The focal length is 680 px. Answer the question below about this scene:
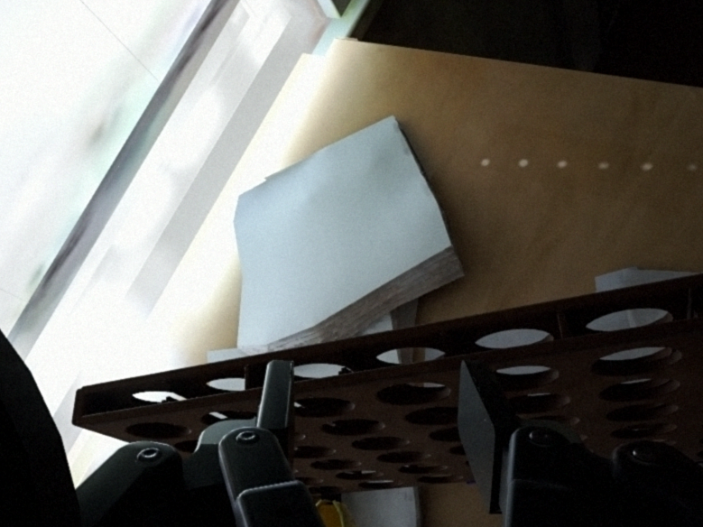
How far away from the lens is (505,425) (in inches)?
5.73

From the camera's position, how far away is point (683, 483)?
0.122 m

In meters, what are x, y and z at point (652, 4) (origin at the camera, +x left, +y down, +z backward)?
(-0.607, -0.521, -1.417)

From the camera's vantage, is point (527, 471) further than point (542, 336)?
No

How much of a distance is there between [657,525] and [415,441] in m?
0.167

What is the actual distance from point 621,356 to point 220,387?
29.1 cm

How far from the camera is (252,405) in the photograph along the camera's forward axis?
0.235 metres

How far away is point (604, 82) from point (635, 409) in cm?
29.8

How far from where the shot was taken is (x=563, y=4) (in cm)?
118.4

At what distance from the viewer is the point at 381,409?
0.244 metres

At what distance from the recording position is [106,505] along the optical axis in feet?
0.369

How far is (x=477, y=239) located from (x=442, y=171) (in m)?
0.069

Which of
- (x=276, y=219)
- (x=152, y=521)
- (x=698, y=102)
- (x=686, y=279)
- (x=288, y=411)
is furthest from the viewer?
(x=276, y=219)

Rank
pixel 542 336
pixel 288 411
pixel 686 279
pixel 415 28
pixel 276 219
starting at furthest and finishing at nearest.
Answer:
pixel 415 28 → pixel 276 219 → pixel 542 336 → pixel 686 279 → pixel 288 411

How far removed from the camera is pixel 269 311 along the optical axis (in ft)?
1.727

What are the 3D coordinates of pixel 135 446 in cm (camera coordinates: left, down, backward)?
(4.2, 3.6, -13.0)

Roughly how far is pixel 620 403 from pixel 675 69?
1277mm

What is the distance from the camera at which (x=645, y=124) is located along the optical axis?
0.488 meters

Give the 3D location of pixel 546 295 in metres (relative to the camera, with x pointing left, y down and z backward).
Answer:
(-0.131, 0.022, -0.463)

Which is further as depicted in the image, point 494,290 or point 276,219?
point 276,219

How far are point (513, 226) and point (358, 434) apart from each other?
263 mm

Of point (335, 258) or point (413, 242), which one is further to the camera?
point (335, 258)

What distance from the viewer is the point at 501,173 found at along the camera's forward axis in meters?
0.517
